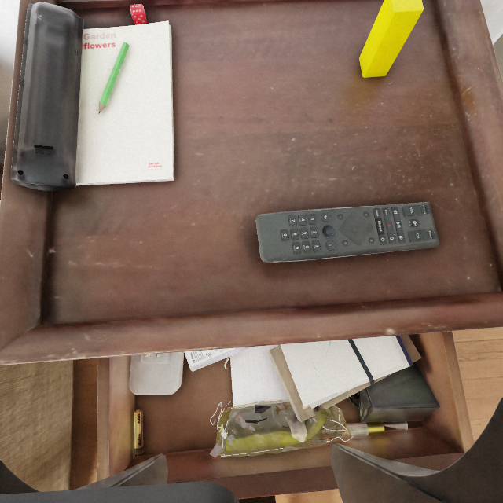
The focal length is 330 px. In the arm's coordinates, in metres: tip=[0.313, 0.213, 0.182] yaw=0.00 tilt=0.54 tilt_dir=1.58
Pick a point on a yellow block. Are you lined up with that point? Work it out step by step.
Yellow block: at (374, 64)
Where the gripper would land: (247, 371)
Offset right in the image ≈ 0.151 m
Offset up in the image ≈ 0.323 m
Image right, in the arm's axes = (cos(yaw), sin(yaw)) = (cos(0.00), sin(0.00)) = (1.000, 0.000)
Image up, in the arm's axes = (-sin(yaw), cos(yaw)) = (0.000, 1.000)
Move = offset right * image right + offset up * image up = 0.151 * (1.000, 0.000) + 0.323 * (0.000, 1.000) = (0.151, 0.323) m
Goal = tip + move = (0.313, 0.213) + (0.151, 0.323) = (0.464, 0.536) m
Length of the move = sqrt(0.151^2 + 0.323^2) = 0.357 m
Lined up (within 0.02 m)? 0.357 >= 0.02, so no
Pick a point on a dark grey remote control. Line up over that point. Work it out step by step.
Dark grey remote control: at (334, 225)
Where the gripper would land: (247, 371)
Offset right in the image ≈ 0.088 m
Offset up in the image ≈ 0.144 m
Image right, in the arm's axes = (cos(yaw), sin(yaw)) = (cos(0.00), sin(0.00)) = (1.000, 0.000)
Image up, in the arm's axes = (-sin(yaw), cos(yaw)) = (0.000, 1.000)
Move = offset right * image right + offset up * image up = 0.088 * (1.000, 0.000) + 0.144 * (0.000, 1.000) = (0.088, 0.144) m
Goal = tip + move = (0.313, 0.213) + (0.088, 0.144) = (0.401, 0.357) m
Length of the move = sqrt(0.088^2 + 0.144^2) = 0.169 m
Lined up to begin with (within 0.02 m)? 0.169 >= 0.02, so no
